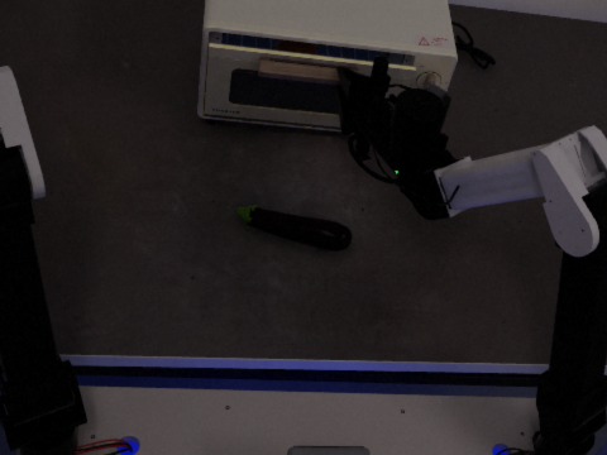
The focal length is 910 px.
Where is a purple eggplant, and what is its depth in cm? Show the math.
Location: (282, 224)
Opposite edges: (241, 217), (352, 240)
Size in pixels = sqrt((352 - 241)^2 + (240 - 217)^2) = 113 px
Actual size: about 15.9 cm
Depth = focal length * actual size / size in pixels = 910 * 15.9 / 113 = 128.0 cm
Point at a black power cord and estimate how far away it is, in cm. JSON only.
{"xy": [474, 52], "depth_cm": 159.0}
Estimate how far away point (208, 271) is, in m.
1.231
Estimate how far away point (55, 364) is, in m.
0.920
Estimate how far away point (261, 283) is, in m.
1.238
